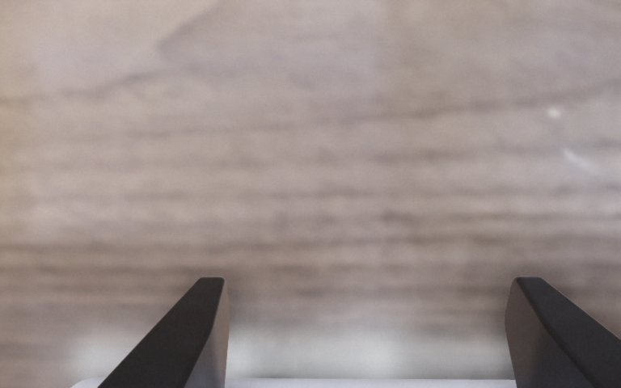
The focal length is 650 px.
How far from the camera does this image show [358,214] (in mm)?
123

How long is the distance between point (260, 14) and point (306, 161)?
1.16 inches

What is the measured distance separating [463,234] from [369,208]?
19 millimetres

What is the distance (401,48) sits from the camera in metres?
0.124

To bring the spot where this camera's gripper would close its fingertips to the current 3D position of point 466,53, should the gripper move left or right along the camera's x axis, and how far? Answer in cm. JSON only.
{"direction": "right", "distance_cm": 2.1}

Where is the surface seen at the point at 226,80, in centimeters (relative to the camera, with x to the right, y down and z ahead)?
(-1.6, -2.2, 12.4)

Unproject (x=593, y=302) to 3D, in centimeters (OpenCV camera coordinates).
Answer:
(5.3, 2.0, 12.2)

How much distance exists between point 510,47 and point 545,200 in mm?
30

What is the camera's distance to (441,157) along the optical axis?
12.3cm

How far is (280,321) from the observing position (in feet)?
0.401

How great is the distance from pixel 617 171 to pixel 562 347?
5.2 cm

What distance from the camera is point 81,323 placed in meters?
0.122

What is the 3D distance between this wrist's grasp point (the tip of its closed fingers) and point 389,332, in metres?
0.019

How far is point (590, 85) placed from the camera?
0.123 metres

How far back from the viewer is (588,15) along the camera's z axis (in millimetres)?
124

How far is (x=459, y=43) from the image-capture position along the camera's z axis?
124 millimetres

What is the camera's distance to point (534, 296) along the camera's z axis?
0.312ft

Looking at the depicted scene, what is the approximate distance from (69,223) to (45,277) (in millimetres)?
11

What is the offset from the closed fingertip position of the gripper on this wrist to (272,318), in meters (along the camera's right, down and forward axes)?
(-0.016, 0.006, 0.016)

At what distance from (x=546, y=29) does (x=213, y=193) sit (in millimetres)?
71

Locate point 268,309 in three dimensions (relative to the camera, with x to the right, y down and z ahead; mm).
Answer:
(-8, 22, 122)
